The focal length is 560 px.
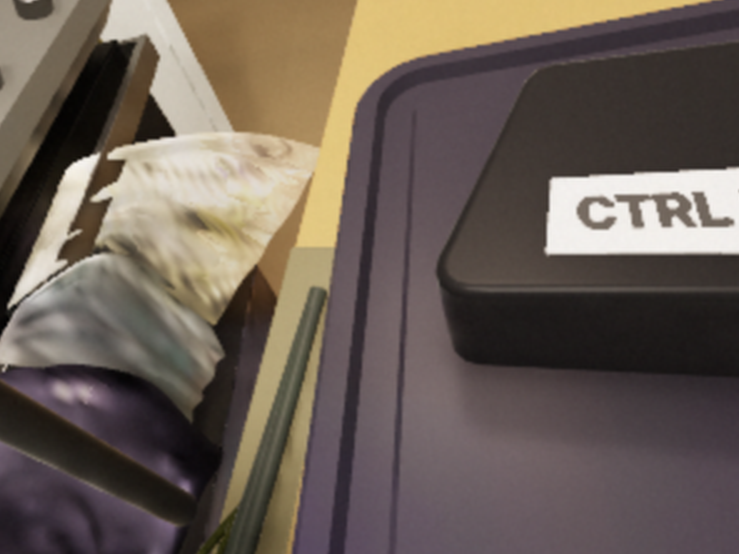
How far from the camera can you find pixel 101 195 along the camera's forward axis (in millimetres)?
561

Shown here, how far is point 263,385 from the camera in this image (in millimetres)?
439

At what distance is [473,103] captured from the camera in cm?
28.3

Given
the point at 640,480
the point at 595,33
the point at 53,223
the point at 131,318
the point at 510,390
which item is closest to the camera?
the point at 640,480

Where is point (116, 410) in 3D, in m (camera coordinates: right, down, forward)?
(-0.268, 0.138, 0.549)

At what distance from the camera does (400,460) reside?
19.6 cm

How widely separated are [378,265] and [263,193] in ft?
2.634

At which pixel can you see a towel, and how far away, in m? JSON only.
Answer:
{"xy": [163, 338], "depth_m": 0.648}

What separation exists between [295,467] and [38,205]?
1.310ft

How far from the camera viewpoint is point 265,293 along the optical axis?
1198 millimetres

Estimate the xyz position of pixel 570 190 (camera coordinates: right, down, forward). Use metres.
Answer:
(0.057, -0.026, 0.176)

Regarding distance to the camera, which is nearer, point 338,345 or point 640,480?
point 640,480

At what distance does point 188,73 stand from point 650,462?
1.133 m

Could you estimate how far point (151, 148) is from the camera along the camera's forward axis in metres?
0.666

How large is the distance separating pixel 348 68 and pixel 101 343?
0.408 metres

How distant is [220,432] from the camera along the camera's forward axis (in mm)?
941

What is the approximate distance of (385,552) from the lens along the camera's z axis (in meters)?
0.186

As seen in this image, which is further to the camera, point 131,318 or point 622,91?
point 131,318
